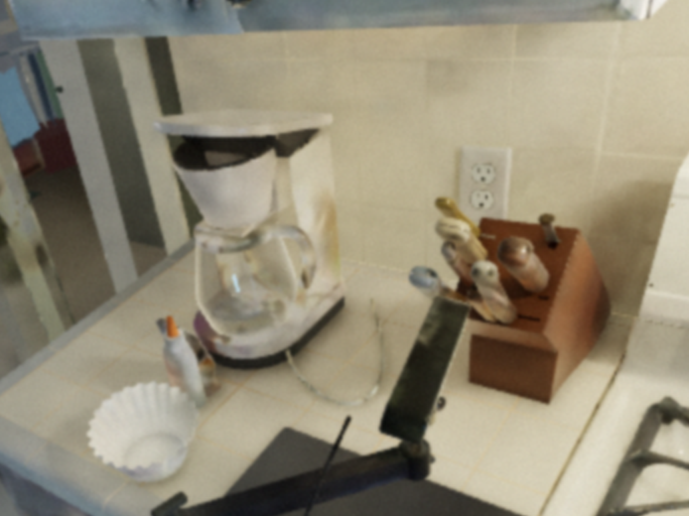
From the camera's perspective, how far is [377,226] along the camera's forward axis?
1.175 metres

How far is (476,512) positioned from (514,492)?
58 millimetres

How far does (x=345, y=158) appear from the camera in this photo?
1.142 m

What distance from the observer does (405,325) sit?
106.0 cm

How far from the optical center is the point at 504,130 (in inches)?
39.51

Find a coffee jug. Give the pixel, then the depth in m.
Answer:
(264, 297), 0.946 m

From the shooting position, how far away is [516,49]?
0.950 m

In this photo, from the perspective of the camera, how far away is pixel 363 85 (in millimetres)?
1069

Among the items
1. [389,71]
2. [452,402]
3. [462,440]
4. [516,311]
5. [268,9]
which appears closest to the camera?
[268,9]

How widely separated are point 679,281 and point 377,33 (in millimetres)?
490

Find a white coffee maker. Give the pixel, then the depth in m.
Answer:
(272, 176), 0.919 m

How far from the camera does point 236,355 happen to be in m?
0.972

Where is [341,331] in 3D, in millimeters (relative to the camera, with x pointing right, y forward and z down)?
(-9, 1058, 113)

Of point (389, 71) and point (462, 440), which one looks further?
point (389, 71)

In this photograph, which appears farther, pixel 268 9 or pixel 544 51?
pixel 544 51

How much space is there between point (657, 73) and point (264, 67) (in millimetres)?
531

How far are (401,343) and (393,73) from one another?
374mm

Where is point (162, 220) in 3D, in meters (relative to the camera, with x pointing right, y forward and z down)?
(-0.385, 1.435, -0.079)

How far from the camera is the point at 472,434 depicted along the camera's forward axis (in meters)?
0.857
